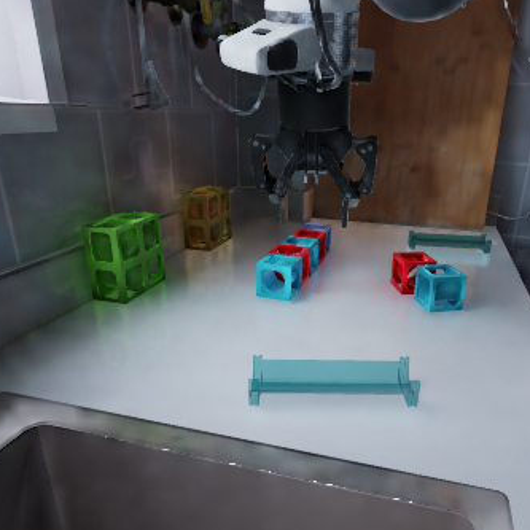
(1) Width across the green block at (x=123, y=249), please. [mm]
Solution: 94 millimetres
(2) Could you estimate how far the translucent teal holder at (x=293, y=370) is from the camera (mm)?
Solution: 395 millimetres
